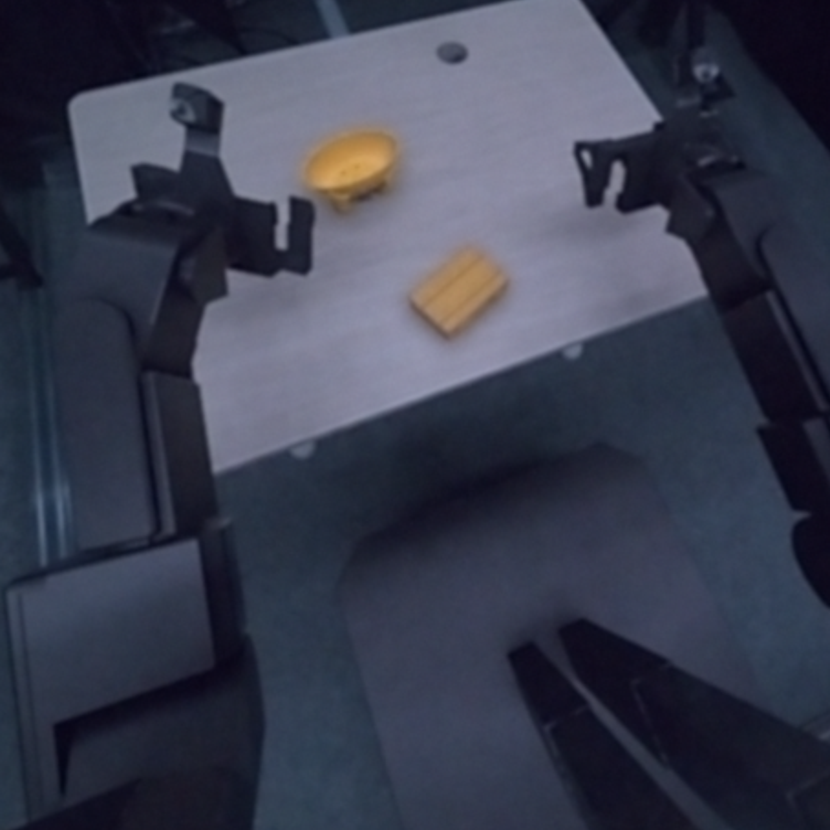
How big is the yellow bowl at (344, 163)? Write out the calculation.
Actual size ≈ 12.5 cm
Edges: (312, 190), (398, 147)
Size in pixels = √((398 − 312)² + (190 − 147)²) = 96 px
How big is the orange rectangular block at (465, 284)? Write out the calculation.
Actual size ≈ 11.0 cm
Edges: (425, 321), (491, 261)
Size in pixels = √((491 − 425)² + (321 − 261)²) = 89 px
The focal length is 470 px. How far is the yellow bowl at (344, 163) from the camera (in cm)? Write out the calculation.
Depth = focal length × actual size ÷ size in pixels = 470 × 12.5 ÷ 96 = 61.2 cm
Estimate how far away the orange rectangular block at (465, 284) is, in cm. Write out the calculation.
Depth = focal length × actual size ÷ size in pixels = 470 × 11.0 ÷ 89 = 58.1 cm
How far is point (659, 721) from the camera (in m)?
0.422
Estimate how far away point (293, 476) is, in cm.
110.1
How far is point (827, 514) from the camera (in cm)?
36.4
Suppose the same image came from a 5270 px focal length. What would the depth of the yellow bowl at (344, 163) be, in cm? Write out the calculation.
Depth = focal length × actual size ÷ size in pixels = 5270 × 12.5 ÷ 96 = 686.2 cm
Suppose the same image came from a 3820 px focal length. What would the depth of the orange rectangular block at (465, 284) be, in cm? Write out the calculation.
Depth = focal length × actual size ÷ size in pixels = 3820 × 11.0 ÷ 89 = 472.1 cm
